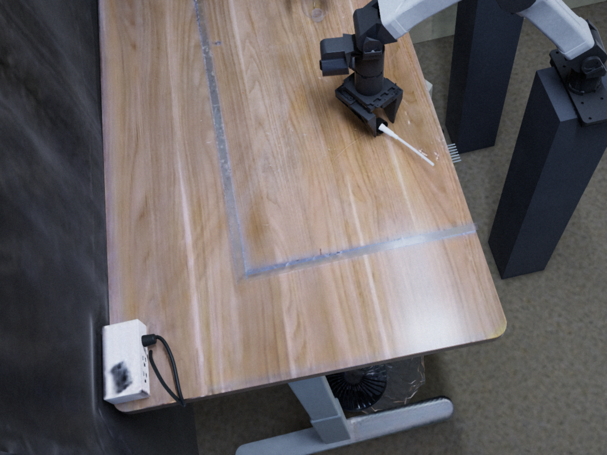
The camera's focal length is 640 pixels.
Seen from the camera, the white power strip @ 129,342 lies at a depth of 1.2m.
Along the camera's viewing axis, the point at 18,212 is 0.9m out.
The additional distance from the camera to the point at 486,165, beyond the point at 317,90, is 0.8m.
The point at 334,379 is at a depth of 1.9m.
